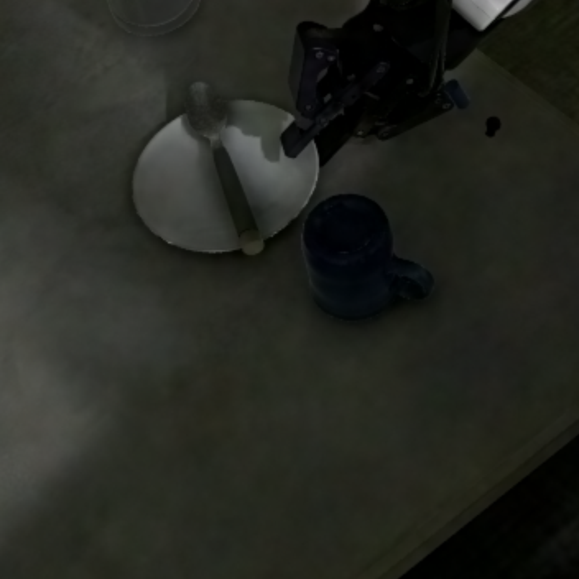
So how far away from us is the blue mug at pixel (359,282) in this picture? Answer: ~24.5 inches.
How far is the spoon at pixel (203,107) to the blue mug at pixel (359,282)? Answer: ~8.7 inches.
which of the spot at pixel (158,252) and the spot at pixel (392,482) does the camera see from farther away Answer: The spot at pixel (158,252).
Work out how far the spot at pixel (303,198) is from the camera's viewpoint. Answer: ~27.6 inches.
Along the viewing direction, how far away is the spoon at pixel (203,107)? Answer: ~29.8 inches.
